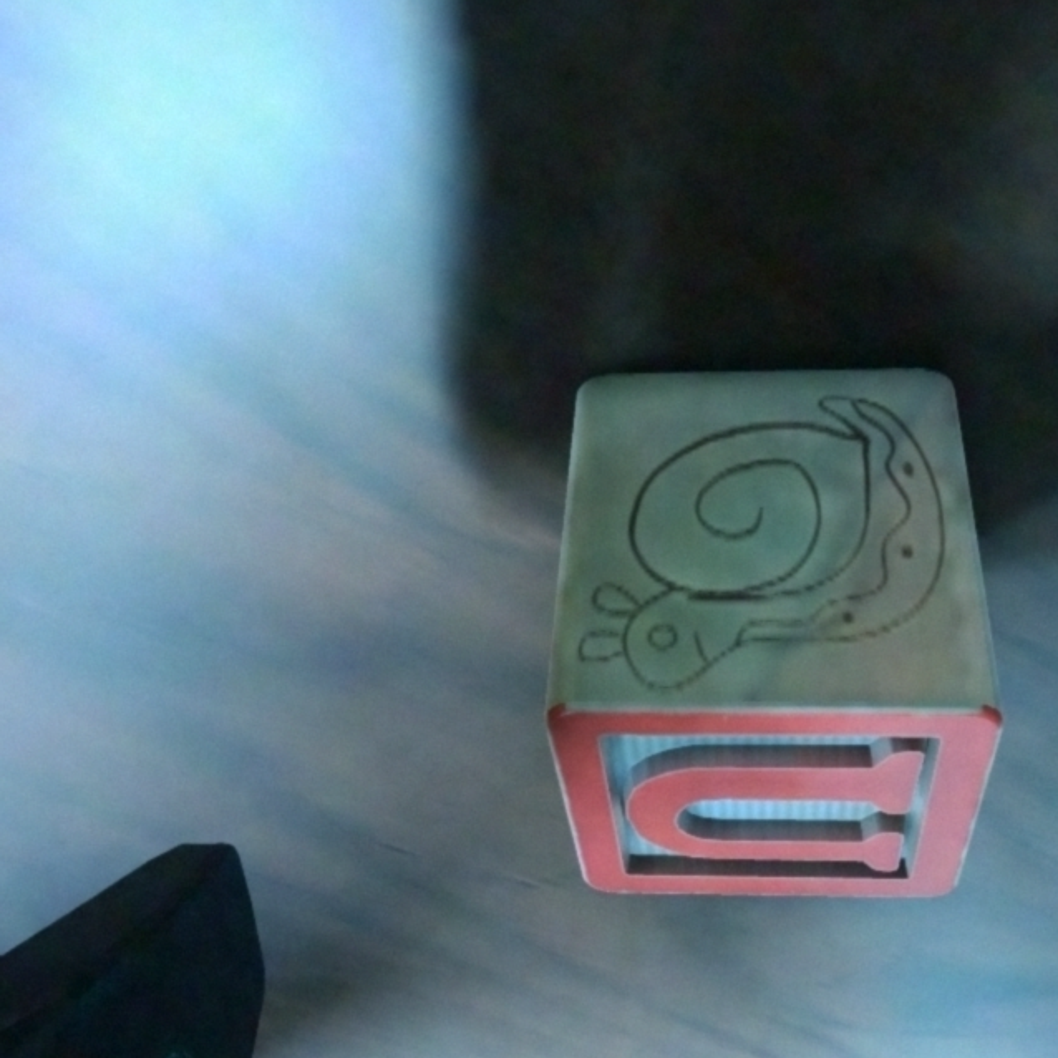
Q: the block at (707, 659) how wide
(in cm) No need to be exact. Number only.
A: 3
Q: How far back from the lens is the block at (707, 659) in cm? No need to be exact. Number only.
A: 9
Q: Roughly how long would you say the block at (707, 659) is in cm? No need to be exact. Number only.
A: 4
